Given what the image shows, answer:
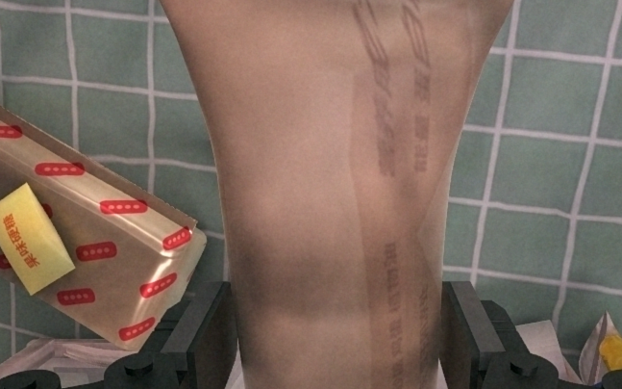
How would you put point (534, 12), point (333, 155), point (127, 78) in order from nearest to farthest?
point (333, 155) < point (534, 12) < point (127, 78)

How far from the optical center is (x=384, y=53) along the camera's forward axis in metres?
0.113

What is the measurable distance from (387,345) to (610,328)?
219 mm

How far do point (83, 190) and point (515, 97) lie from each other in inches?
9.00

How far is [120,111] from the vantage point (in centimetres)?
34.8

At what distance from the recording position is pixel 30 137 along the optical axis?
0.328m

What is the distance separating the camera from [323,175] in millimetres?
113

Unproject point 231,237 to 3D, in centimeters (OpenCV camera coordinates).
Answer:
(-1.7, 0.9, 12.7)

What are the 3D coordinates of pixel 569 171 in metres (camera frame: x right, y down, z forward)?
(0.135, -0.012, 0.300)

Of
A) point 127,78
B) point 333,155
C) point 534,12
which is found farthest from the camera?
point 127,78

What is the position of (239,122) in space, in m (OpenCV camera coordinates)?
(-0.014, -0.014, 0.117)

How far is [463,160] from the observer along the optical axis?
1.014 ft

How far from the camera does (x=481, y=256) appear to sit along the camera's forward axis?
31.9 cm

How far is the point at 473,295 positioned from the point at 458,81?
0.164 ft

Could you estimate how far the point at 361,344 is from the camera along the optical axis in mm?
122

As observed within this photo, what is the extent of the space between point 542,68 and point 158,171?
8.62 inches

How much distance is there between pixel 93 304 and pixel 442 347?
23.4 cm

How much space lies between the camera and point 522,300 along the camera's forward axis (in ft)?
1.048

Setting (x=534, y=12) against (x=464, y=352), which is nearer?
(x=464, y=352)

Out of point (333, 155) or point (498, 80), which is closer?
point (333, 155)

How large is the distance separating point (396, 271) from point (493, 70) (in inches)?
8.24

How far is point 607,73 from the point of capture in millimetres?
288
